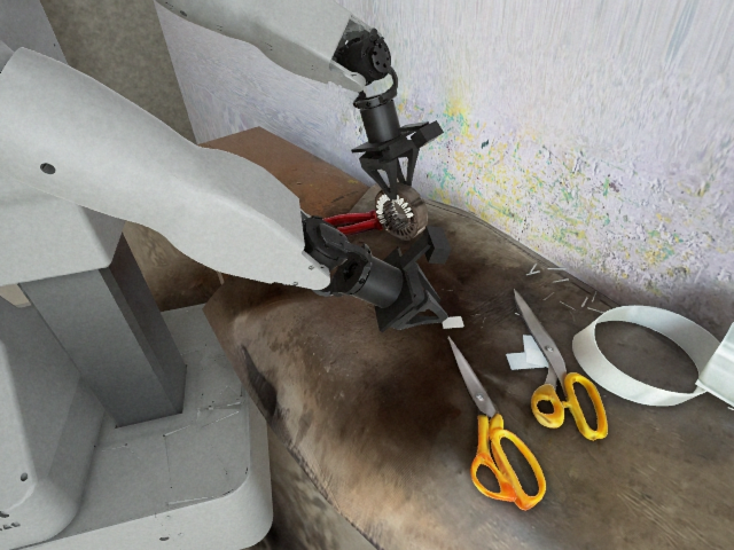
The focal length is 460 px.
Q1. What is the Euclidean distance between the toothed metallic ring at (420, 211) and the surface at (403, 317)? Spell it out.
A1. twenty-five centimetres

Q2. What depth does the camera see the toothed metallic ring at (420, 211) at? Spell it out.
A2. seventy-eight centimetres

Q3. the camera and the yellow scissors at (544, 345) more than 130 centimetres apart? Answer yes or no.
A3. no

Q4. Please report the distance between the lens and the surface at (510, 16). Spell it out.
A4. sixty-seven centimetres

Q5. Is the surface at (226, 532) more in the foreground than the surface at (646, 477)? Answer yes or no.
A5. no

Q6. is the camera less than 30 centimetres away from the surface at (554, 393)
Answer yes or no.
A6. no

